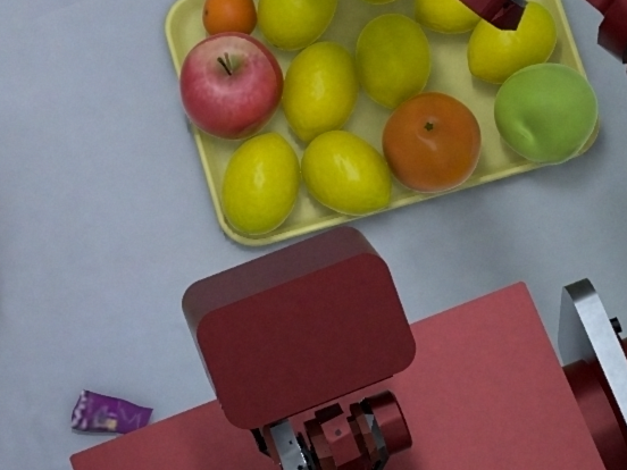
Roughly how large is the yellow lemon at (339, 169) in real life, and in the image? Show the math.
Actual size ≈ 7.4 cm
Opposite edges: (304, 152), (390, 195)
Size in pixels = √((390 - 304)² + (195 - 152)²) = 96 px
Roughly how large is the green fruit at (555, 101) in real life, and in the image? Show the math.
Actual size ≈ 7.9 cm
Opposite edges: (510, 147), (582, 75)
Size in pixels = √((582 - 510)² + (147 - 75)²) = 102 px
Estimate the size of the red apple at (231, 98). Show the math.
Actual size ≈ 8.5 cm
Opposite edges: (231, 32), (231, 140)
Size in pixels = 140 - 32 = 108 px
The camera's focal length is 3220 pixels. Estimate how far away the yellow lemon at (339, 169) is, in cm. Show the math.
Depth = focal length × actual size / size in pixels = 3220 × 7.4 / 96 = 248.2 cm
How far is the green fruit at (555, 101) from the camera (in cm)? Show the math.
Depth = focal length × actual size / size in pixels = 3220 × 7.9 / 102 = 249.4 cm
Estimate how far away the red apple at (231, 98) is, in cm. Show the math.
Depth = focal length × actual size / size in pixels = 3220 × 8.5 / 108 = 253.4 cm
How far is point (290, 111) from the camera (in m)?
2.50
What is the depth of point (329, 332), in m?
1.69
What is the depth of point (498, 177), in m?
2.50
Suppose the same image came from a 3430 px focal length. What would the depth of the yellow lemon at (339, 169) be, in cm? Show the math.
Depth = focal length × actual size / size in pixels = 3430 × 7.4 / 96 = 264.4 cm
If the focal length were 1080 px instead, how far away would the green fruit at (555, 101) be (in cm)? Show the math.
Depth = focal length × actual size / size in pixels = 1080 × 7.9 / 102 = 83.6 cm
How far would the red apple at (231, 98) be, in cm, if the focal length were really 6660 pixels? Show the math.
Depth = focal length × actual size / size in pixels = 6660 × 8.5 / 108 = 524.2 cm
